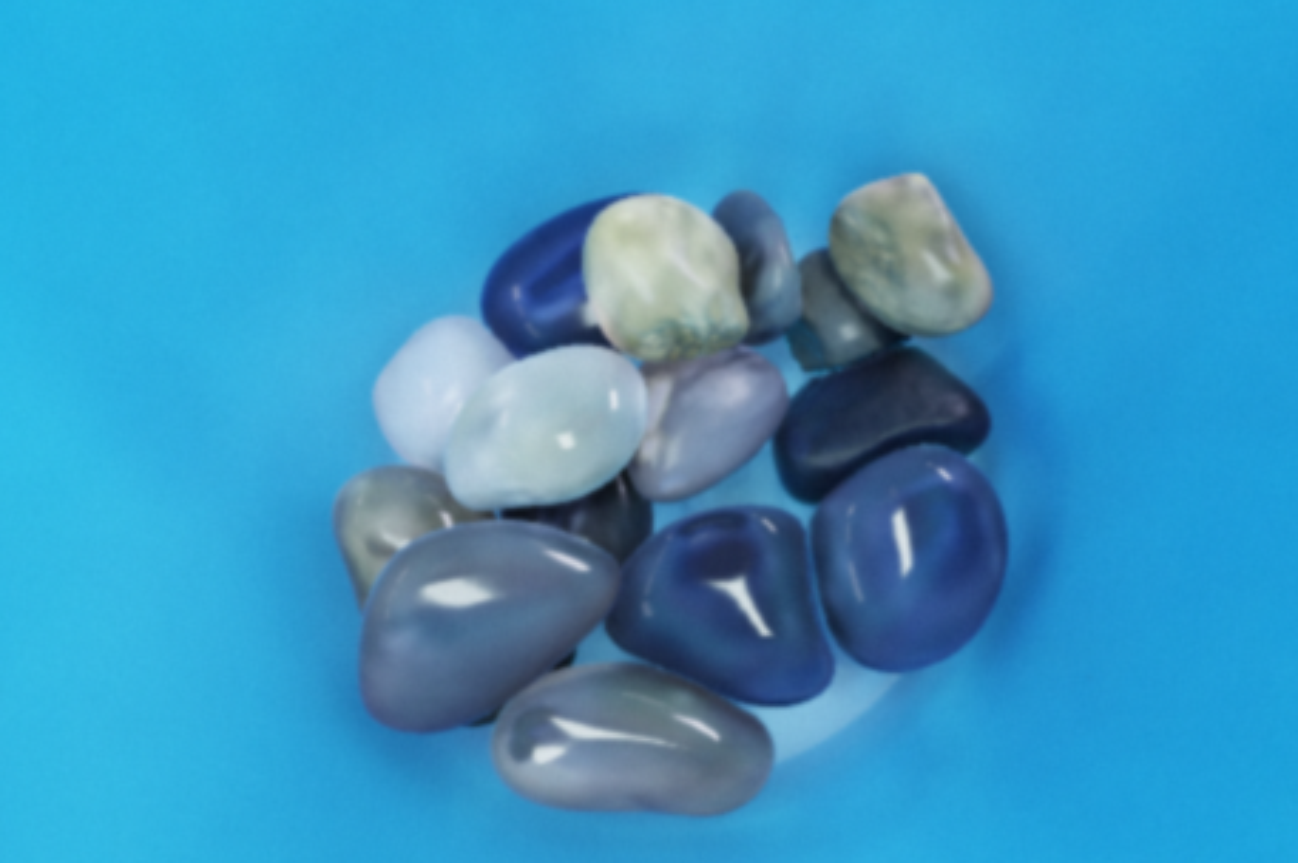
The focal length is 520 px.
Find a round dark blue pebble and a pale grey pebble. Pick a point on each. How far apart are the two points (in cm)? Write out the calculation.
Round dark blue pebble: pixel (893, 574), depth ≈ 11.0 cm
Pale grey pebble: pixel (600, 407), depth ≈ 11.1 cm
Difference in the image plane ≈ 7.1 cm
Depth difference = 11.1 - 11.0 = 0.1 cm
Total distance = √(difference in the image plane² + depth difference²) = √(7.1² + 0.1²) = 7.1 cm
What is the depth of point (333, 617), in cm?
11.8
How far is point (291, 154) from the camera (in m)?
0.11
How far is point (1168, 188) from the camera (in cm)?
8.5
